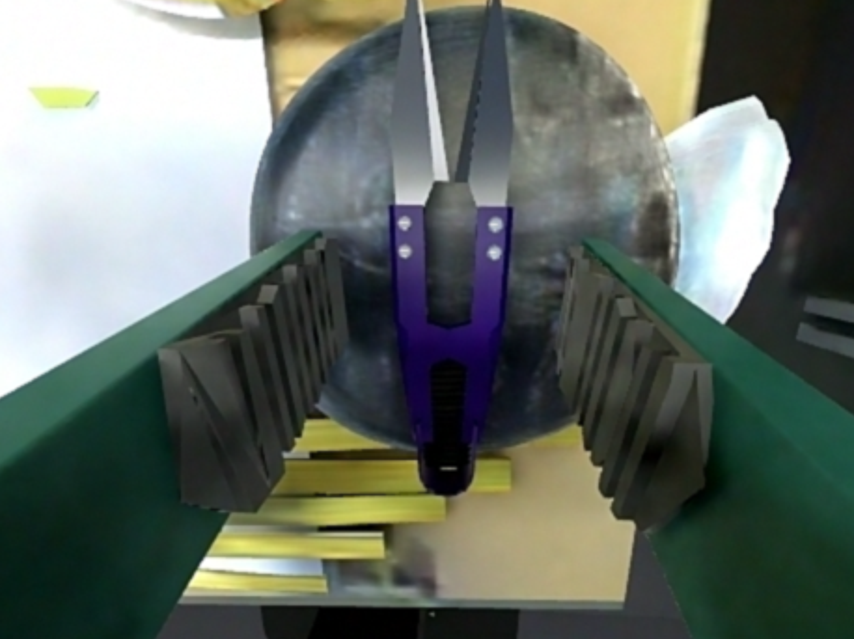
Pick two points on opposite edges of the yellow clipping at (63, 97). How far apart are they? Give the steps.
Physical span ≈ 2.1 cm
Opposite edges: (35, 97), (92, 97)
Span in pixels = 92 - 35 = 57 px
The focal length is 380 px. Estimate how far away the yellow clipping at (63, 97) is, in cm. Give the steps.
Distance from the camera = focal length · physical span / span in pixels = 380 · 2.1 / 57 = 14.0 cm
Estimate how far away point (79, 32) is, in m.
0.130
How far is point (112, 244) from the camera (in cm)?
14.8
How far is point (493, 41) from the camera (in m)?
0.074
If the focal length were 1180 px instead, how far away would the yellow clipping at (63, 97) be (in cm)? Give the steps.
Distance from the camera = focal length · physical span / span in pixels = 1180 · 2.1 / 57 = 43.5 cm
